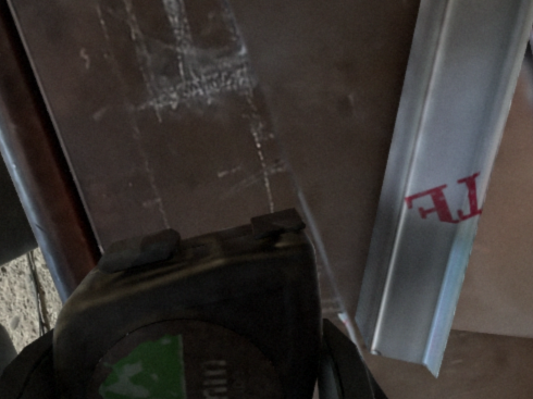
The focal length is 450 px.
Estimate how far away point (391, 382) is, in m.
0.271
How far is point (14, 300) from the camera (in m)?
1.084
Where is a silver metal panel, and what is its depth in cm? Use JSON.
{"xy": [471, 82], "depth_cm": 18.3}
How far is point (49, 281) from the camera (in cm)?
106.5
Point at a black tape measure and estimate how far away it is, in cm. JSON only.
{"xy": [158, 345], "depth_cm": 11.3}
